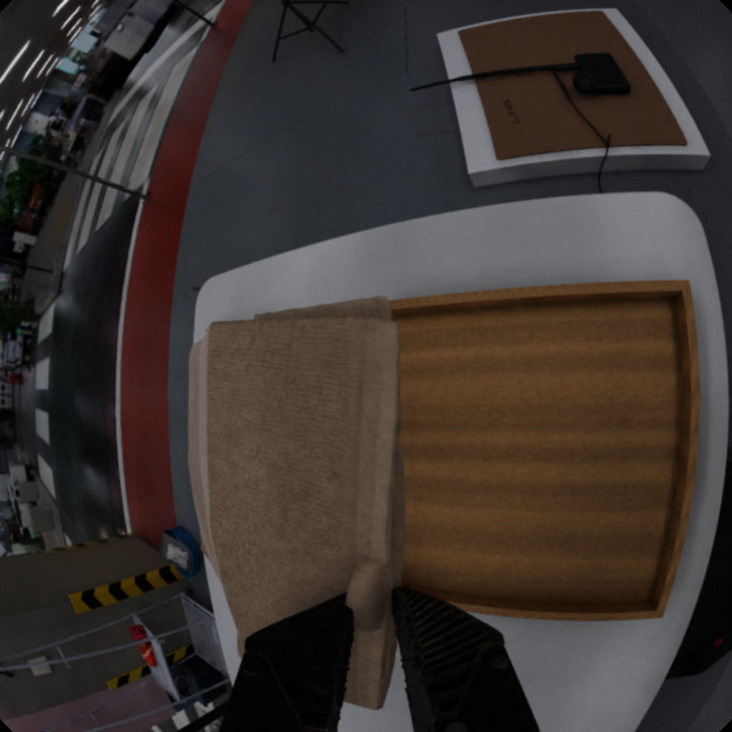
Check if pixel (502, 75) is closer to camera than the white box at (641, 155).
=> no
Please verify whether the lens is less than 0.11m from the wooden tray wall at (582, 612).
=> no
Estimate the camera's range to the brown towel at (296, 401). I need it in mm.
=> around 126mm
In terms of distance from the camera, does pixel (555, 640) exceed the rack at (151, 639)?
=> no
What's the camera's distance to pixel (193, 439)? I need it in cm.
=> around 24.6cm
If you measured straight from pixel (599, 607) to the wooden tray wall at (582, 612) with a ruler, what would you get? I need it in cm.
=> around 1.7cm
